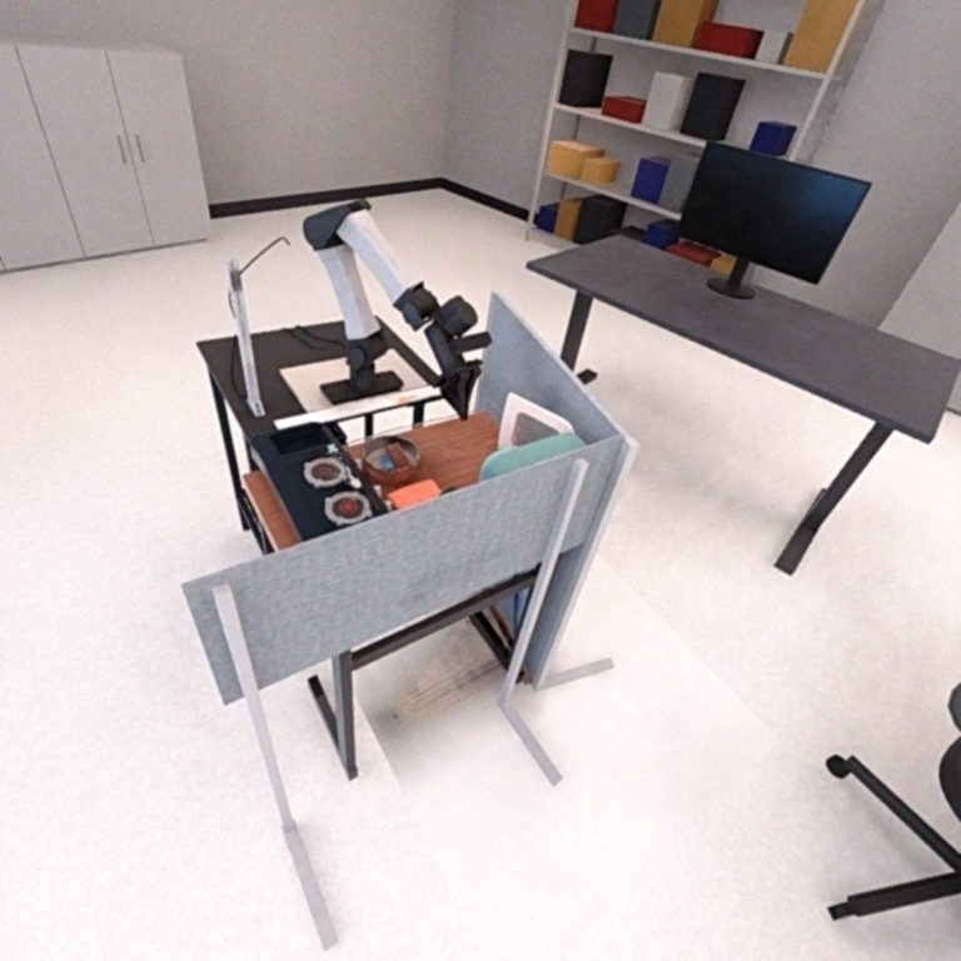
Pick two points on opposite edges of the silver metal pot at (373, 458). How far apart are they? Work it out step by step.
True size ≈ 11.5 cm
Edges: (364, 459), (419, 459)
Apparent size = 419 - 364 = 55 px
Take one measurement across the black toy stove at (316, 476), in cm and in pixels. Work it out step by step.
True size ≈ 16.8 cm
Edges: (275, 499), (352, 458)
Apparent size = √((352 - 275)² + (499 - 458)²) = 87 px
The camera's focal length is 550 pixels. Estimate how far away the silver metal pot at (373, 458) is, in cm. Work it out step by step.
Distance = focal length · true size / apparent size = 550 · 11.5 / 55 = 115.0 cm
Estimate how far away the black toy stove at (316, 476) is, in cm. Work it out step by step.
Distance = focal length · true size / apparent size = 550 · 16.8 / 87 = 106.2 cm
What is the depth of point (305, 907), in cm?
116.9
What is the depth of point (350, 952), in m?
1.124
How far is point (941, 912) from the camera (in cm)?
131.8
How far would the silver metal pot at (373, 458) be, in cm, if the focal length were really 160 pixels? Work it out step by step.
Distance = focal length · true size / apparent size = 160 · 11.5 / 55 = 33.5 cm
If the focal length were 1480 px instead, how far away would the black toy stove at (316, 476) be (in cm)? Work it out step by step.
Distance = focal length · true size / apparent size = 1480 · 16.8 / 87 = 285.8 cm
